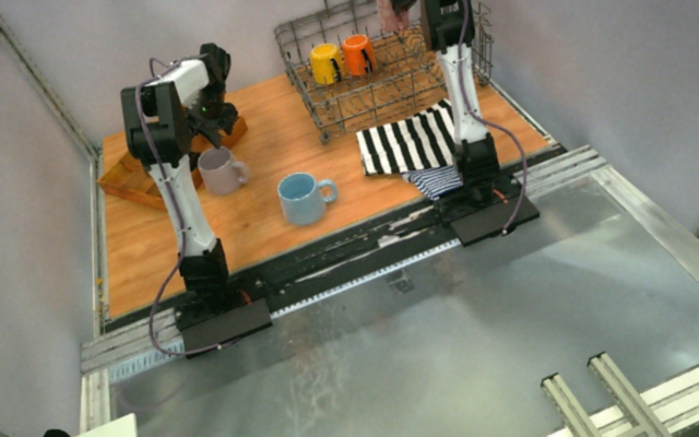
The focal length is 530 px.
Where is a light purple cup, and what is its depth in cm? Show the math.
Pixel: (223, 173)
Edge pixels: (203, 179), (239, 161)
Size in the image = sqrt((239 - 203)^2 + (179 - 161)^2) = 40 px
Real size ≈ 10.4 cm
Distance from the camera = focal length * real size / size in the image = 530 * 10.4 / 40 = 137.8 cm
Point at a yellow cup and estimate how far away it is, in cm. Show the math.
Pixel: (326, 61)
Edge pixels: (312, 67), (341, 60)
Size in the image = sqrt((341 - 312)^2 + (67 - 60)^2) = 30 px
Real size ≈ 8.5 cm
Distance from the camera = focal length * real size / size in the image = 530 * 8.5 / 30 = 150.2 cm
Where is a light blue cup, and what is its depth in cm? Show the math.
Pixel: (304, 204)
Edge pixels: (280, 205), (337, 188)
Size in the image = sqrt((337 - 280)^2 + (205 - 188)^2) = 59 px
Real size ≈ 13.6 cm
Distance from the camera = focal length * real size / size in the image = 530 * 13.6 / 59 = 122.2 cm
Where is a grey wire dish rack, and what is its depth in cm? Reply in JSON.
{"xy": [307, 99], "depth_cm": 143.1}
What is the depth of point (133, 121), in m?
0.894
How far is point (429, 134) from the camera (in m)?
1.339
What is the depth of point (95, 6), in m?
1.384
